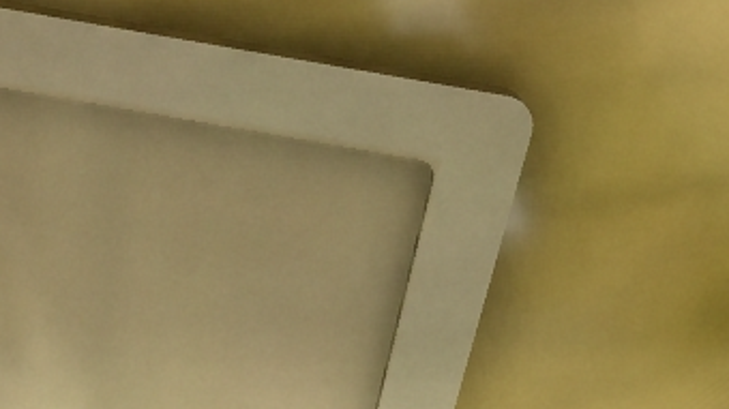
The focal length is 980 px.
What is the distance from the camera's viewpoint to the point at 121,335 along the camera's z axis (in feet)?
0.384

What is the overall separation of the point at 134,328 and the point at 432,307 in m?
0.036

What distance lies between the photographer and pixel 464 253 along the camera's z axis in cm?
11.2

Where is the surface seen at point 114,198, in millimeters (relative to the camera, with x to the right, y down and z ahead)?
(-29, -1, 110)

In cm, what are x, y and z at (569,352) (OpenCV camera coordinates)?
(2.5, 1.8, 12.2)

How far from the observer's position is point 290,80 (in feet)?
0.339

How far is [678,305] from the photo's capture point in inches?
4.73

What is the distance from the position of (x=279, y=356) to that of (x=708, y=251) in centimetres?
5.2

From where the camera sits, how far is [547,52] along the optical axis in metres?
0.108

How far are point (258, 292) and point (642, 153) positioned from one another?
0.152 feet

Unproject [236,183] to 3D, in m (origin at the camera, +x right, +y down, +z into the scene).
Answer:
(-0.014, -0.002, 0.110)

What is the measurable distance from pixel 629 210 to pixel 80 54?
0.210 ft

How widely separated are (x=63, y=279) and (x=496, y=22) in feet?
0.190

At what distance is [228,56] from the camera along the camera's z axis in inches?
4.02

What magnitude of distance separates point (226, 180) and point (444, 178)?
2.4cm

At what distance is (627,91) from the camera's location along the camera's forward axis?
0.110m

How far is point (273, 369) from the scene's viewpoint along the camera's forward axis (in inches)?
4.70

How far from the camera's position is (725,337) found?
0.400 feet
